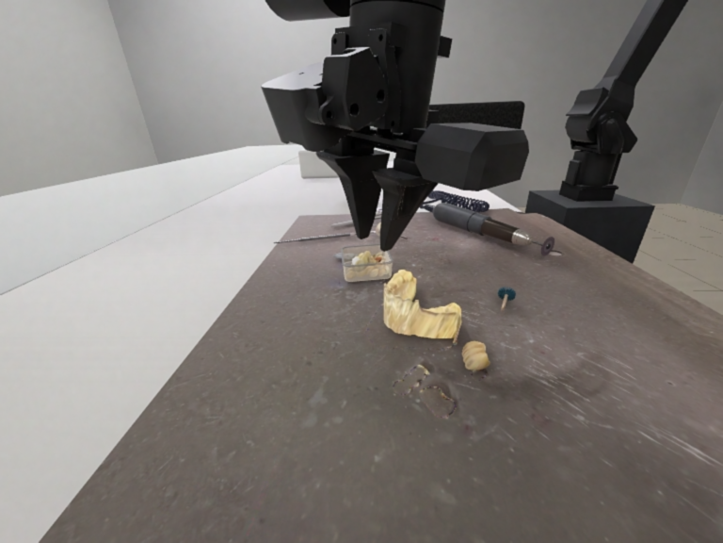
Quick one: depth of the clear plastic box at (382, 271) in mm? 288 mm.
please estimate depth for the yellow dental model at (402, 311)
Give it in mm. 212 mm.
Depth reading at the gray rotary handpiece at (473, 225) in mm? 391 mm.
